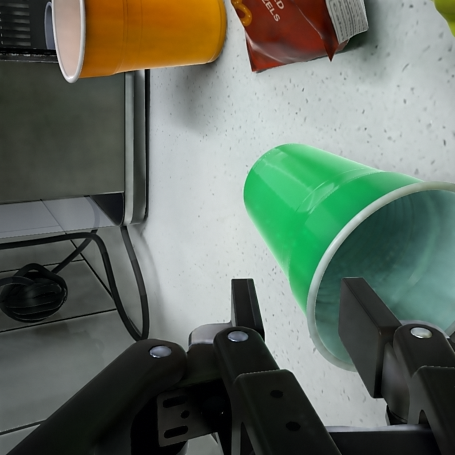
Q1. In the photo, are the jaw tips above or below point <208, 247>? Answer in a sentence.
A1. In the photo, the jaw tips are below point <208, 247>.

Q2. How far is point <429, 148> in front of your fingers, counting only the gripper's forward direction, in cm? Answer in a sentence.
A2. Looking down the gripper's axis, the fingertips are behind point <429, 148> by 9.8 cm.

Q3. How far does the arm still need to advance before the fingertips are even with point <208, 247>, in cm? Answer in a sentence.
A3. Ignoring sideways offset, point <208, 247> is ahead of the fingertips along the gripper's pointing direction by 30.9 cm.

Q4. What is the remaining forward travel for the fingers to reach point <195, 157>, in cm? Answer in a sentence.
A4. Only counting the approach direction, point <195, 157> is forward of the fingertip plane by 33.5 cm.

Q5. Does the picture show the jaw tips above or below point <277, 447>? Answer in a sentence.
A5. The jaw tips appear above point <277, 447> in the picture.

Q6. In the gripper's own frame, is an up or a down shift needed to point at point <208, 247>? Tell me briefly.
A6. It's down in the gripper's frame.

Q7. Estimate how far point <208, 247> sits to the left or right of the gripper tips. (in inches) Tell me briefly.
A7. Measured left/right from the fingertips, point <208, 247> sits 1.0 in left.

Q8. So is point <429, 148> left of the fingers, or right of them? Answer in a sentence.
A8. For alignment with point <429, 148>, the direction of travel is right.

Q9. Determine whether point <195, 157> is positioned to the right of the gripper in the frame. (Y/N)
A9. N.

